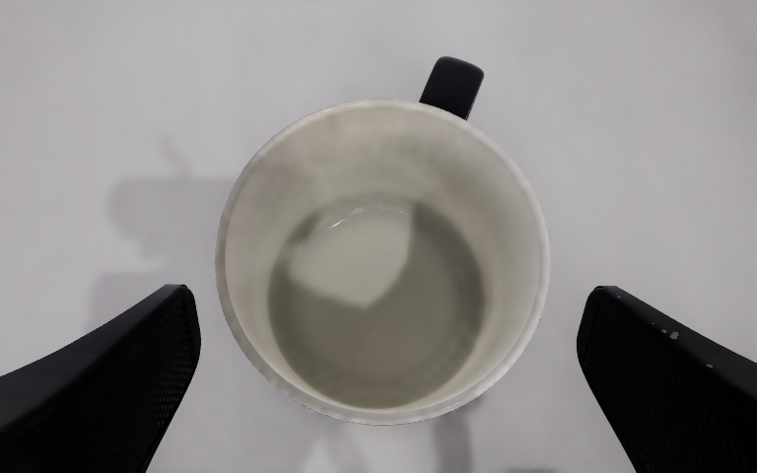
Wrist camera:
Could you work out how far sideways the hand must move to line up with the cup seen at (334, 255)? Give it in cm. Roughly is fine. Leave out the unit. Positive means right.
-2
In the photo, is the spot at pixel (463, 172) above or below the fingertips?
above
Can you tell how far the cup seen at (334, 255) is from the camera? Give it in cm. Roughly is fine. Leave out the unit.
20
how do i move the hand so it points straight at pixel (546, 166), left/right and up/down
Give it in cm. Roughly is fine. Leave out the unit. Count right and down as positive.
(8, 0)
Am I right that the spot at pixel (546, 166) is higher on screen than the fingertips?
yes
